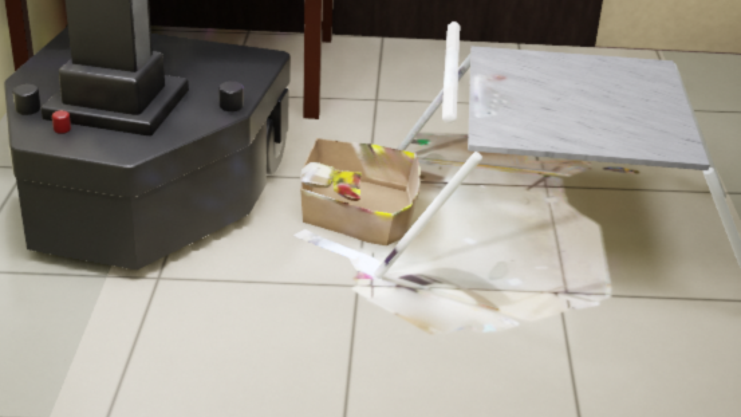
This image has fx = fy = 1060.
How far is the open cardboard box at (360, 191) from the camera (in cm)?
234.3
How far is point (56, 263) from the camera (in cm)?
226.2
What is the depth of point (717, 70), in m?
3.12
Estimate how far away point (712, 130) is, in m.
2.81
